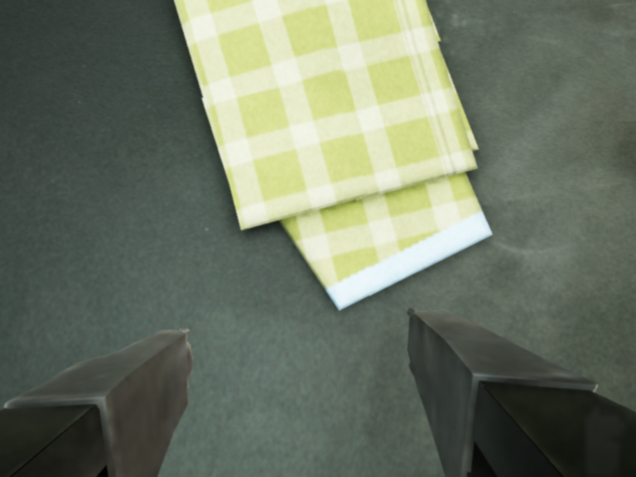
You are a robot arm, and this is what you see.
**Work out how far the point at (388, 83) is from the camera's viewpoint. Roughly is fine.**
about 11 inches

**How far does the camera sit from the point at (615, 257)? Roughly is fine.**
about 11 inches

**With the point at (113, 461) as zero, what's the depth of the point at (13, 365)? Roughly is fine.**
about 9 inches

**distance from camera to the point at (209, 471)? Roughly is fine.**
about 11 inches

